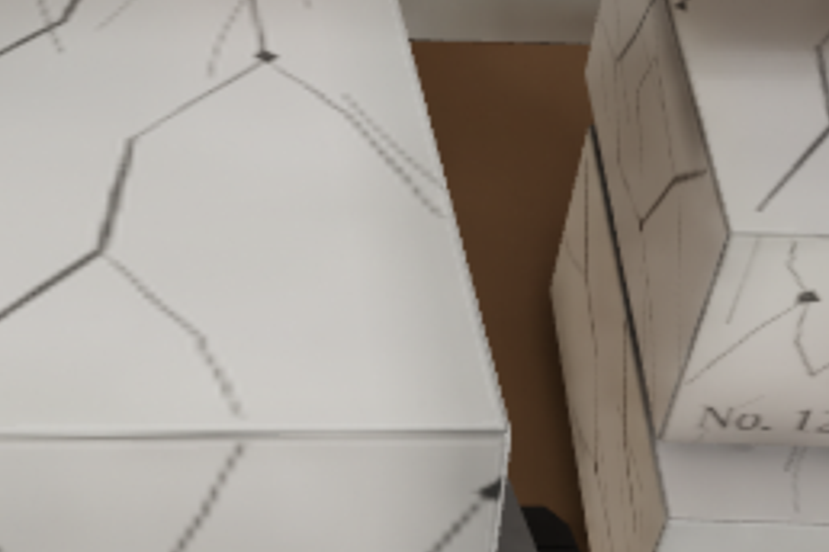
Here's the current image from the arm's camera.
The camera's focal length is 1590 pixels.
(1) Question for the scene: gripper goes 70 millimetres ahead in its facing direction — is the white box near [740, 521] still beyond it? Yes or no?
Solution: yes
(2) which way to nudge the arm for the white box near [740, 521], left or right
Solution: right
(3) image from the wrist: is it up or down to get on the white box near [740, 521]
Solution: down
